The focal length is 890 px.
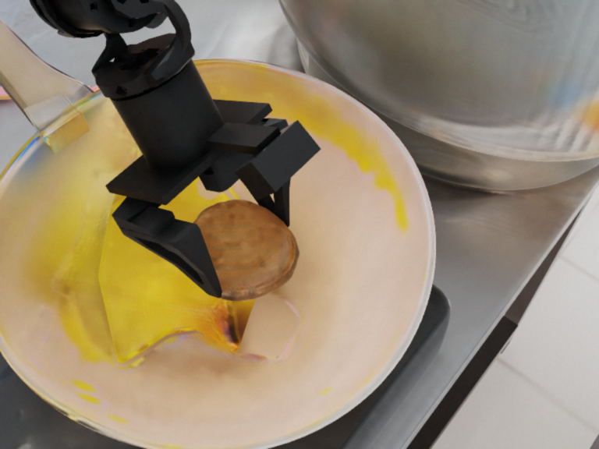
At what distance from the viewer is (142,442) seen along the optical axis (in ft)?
1.680

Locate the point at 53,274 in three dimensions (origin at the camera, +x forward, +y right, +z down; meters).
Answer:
(0.644, -0.179, 0.037)

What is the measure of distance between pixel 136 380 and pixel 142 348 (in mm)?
24

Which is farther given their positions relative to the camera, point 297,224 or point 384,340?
point 297,224

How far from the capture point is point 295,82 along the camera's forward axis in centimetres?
68.2

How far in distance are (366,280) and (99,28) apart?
263 millimetres

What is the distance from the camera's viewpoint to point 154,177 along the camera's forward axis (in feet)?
1.851

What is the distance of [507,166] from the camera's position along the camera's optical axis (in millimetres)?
849

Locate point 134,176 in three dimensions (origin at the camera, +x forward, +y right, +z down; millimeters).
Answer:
(577, -108, -31)

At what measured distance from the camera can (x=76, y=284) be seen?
2.139 feet

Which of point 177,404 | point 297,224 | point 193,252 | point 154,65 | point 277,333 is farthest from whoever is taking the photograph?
point 297,224

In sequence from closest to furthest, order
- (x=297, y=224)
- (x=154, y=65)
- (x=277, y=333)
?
1. (x=154, y=65)
2. (x=277, y=333)
3. (x=297, y=224)

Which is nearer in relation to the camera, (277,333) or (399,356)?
(399,356)

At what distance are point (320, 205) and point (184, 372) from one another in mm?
169

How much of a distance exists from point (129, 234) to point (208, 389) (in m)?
0.122

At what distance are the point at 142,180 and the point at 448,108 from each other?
11.77 inches

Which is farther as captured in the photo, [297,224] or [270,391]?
[297,224]

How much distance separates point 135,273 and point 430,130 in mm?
293

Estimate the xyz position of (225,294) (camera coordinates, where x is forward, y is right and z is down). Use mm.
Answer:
(609, -51, 48)

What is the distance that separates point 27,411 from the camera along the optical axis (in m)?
0.636

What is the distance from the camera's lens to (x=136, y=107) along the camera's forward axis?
539 mm

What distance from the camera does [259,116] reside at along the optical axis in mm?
581

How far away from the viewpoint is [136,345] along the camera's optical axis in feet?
2.062
